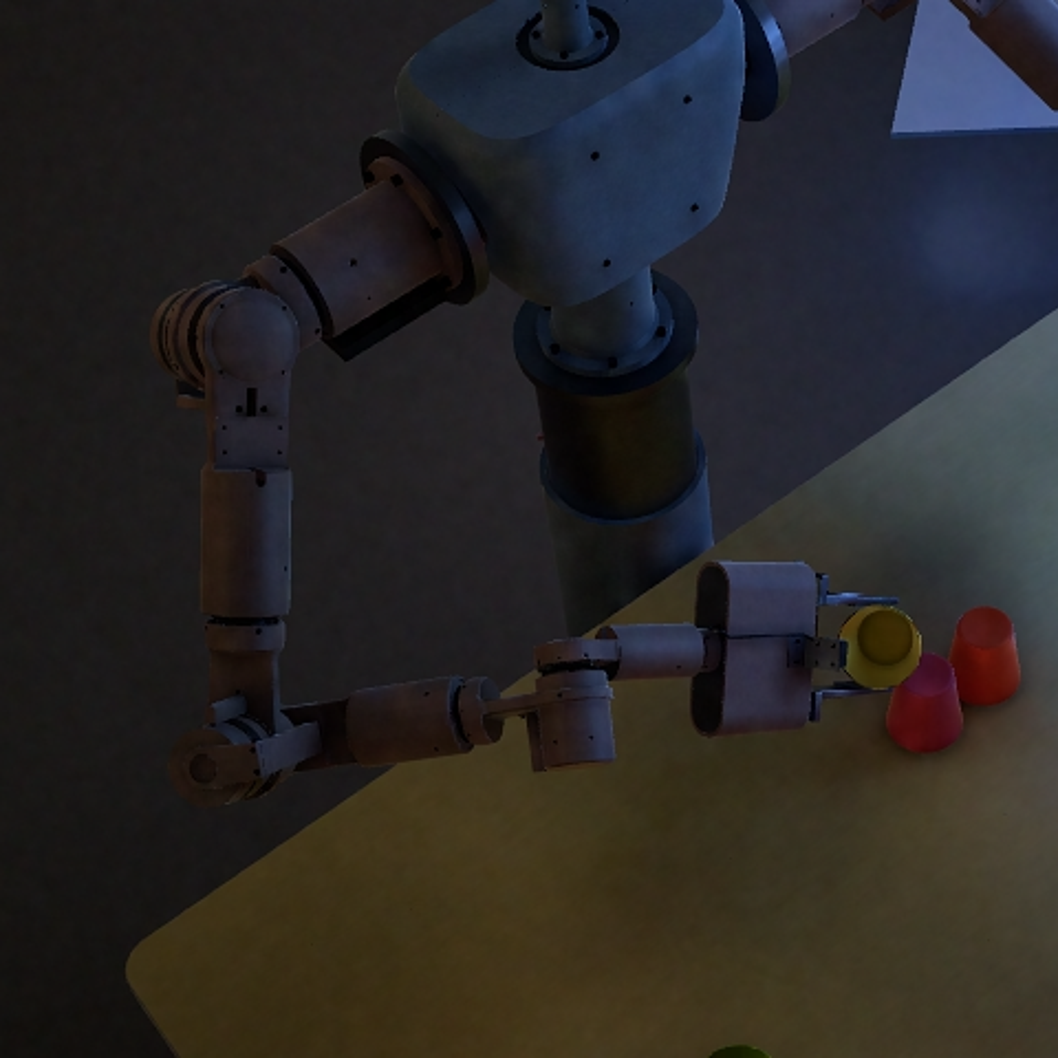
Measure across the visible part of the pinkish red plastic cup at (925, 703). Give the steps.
Physical span ≈ 6.6 cm
Endpoints: (890, 703), (958, 703)
Apparent span = 958 - 890 = 68 px
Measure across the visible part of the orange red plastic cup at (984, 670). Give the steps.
Physical span ≈ 10.0 cm
Endpoints: (975, 608), (990, 705)
Apparent span = √((990 - 975)² + (705 - 608)²) = 98 px
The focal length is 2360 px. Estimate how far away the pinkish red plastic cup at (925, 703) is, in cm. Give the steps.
Distance from the camera = focal length · physical span / apparent span = 2360 · 6.6 / 68 = 229.1 cm
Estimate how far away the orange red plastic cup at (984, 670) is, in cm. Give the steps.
Distance from the camera = focal length · physical span / apparent span = 2360 · 10.0 / 98 = 240.8 cm
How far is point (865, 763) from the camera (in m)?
2.31
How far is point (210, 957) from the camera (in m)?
2.21
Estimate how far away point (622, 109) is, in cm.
201.9
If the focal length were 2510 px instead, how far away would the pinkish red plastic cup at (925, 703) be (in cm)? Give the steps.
Distance from the camera = focal length · physical span / apparent span = 2510 · 6.6 / 68 = 243.6 cm
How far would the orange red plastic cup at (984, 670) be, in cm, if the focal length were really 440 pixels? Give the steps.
Distance from the camera = focal length · physical span / apparent span = 440 · 10.0 / 98 = 44.9 cm
